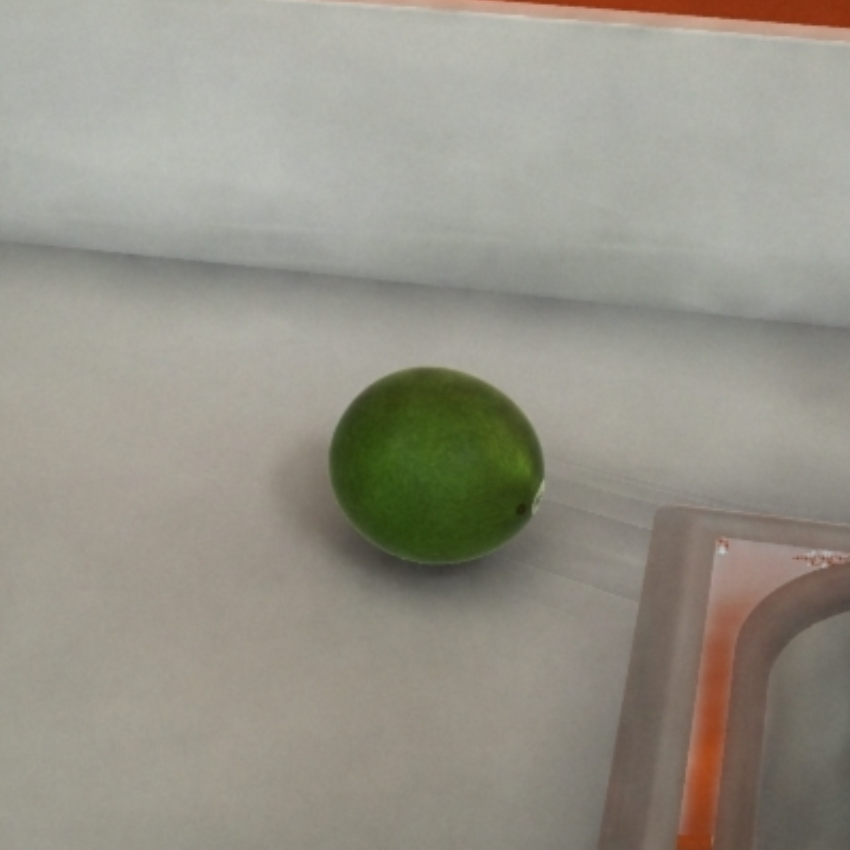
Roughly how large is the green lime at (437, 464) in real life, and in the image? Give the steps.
Actual size ≈ 6.1 cm
Opposite edges: (328, 464), (544, 464)
Apparent size = 544 - 328 = 216 px
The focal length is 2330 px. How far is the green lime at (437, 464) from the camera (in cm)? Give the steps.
Distance = focal length × actual size / apparent size = 2330 × 6.1 / 216 = 65.8 cm
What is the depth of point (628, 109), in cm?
78.1
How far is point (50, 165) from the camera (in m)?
0.842
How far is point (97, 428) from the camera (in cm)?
74.7
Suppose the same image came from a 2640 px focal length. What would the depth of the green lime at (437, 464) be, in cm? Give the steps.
Distance = focal length × actual size / apparent size = 2640 × 6.1 / 216 = 74.6 cm
